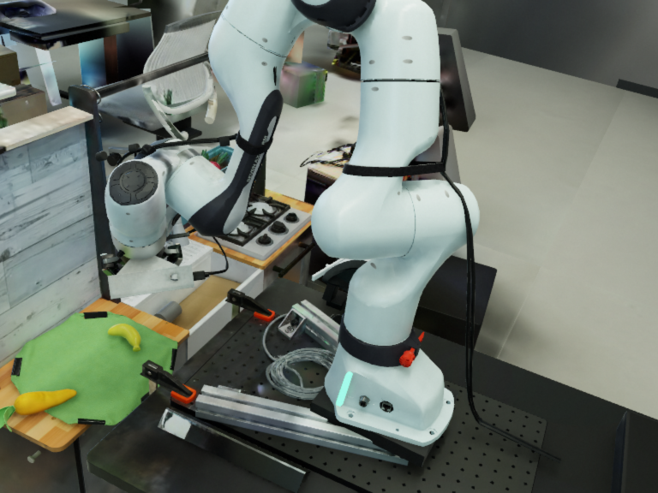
Query: Measure how far the surface at (x=207, y=440) and the orange-yellow carrot located at (x=53, y=400) are from each other.
Result: about 0.39 metres
Query: Measure how far the surface at (x=47, y=415) and the yellow banana located at (x=125, y=332) are from each other.
Result: about 0.24 metres
Query: Measure how far the surface at (x=84, y=127) and the surface at (x=108, y=103) are from each other.
Result: about 1.74 metres
Query: Measure how far the surface at (x=580, y=375) and the surface at (x=596, y=375) are from each other.
Result: about 0.07 metres
Query: The yellow banana located at (x=125, y=332) vs the surface at (x=354, y=188): how much deeper into the scene is the first?
Result: about 0.56 metres
Query: Depth of the surface at (x=580, y=375) from the viewer?
Result: about 2.36 metres
Query: Checking: how far is the surface at (x=47, y=415) from my camera right now?
Result: about 1.23 metres
Query: please estimate depth for the orange-yellow carrot located at (x=53, y=400)
Result: about 1.24 metres
